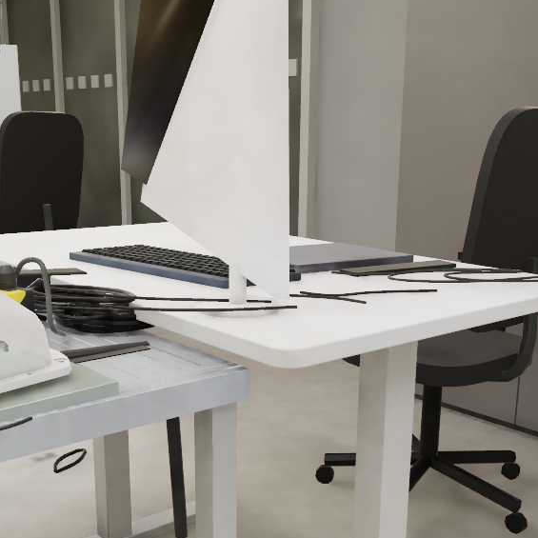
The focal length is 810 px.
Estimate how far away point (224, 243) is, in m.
1.104
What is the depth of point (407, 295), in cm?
124.4
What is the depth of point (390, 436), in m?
1.280
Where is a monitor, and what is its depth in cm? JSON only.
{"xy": [205, 188], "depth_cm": 108.8}
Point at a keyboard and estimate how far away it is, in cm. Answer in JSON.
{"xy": [190, 270], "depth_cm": 134.8}
